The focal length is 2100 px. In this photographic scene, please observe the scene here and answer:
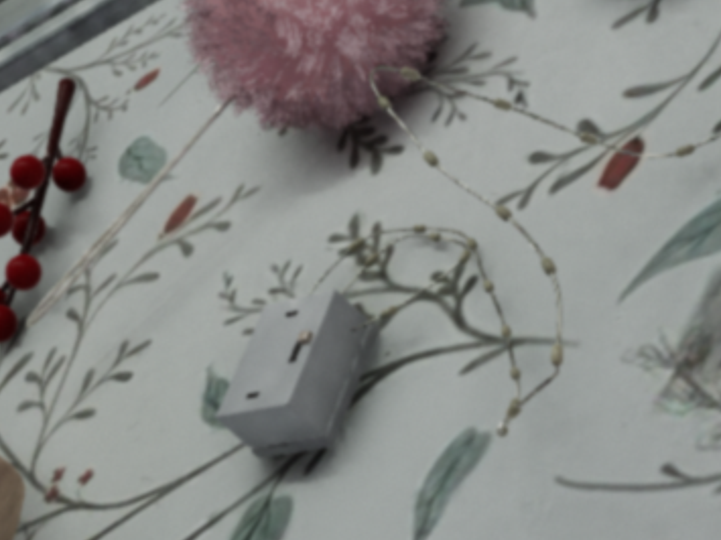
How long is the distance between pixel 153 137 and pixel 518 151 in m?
0.14

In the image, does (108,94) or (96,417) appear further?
(108,94)

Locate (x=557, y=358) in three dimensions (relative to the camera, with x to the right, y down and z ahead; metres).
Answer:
(0.026, 0.012, 0.276)

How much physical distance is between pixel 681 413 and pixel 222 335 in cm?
13.1

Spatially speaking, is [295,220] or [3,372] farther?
[3,372]

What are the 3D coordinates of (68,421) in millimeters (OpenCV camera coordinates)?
(-62, 32, 446)

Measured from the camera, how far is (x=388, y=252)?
404mm

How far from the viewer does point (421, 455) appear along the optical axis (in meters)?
0.36

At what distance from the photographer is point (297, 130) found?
0.46 meters

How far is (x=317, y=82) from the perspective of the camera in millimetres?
426

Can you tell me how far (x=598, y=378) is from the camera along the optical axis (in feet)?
1.11

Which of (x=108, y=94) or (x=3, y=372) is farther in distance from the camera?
(x=108, y=94)

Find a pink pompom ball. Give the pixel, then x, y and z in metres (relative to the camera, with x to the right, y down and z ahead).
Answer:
(301, 1), at (-0.012, -0.054, 0.423)

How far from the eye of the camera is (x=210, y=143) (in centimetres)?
48.5

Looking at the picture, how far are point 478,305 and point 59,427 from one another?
0.378ft

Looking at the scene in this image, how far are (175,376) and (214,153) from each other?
0.07 metres

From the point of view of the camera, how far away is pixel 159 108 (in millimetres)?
516

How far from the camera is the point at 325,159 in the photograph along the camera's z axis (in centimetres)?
44.4
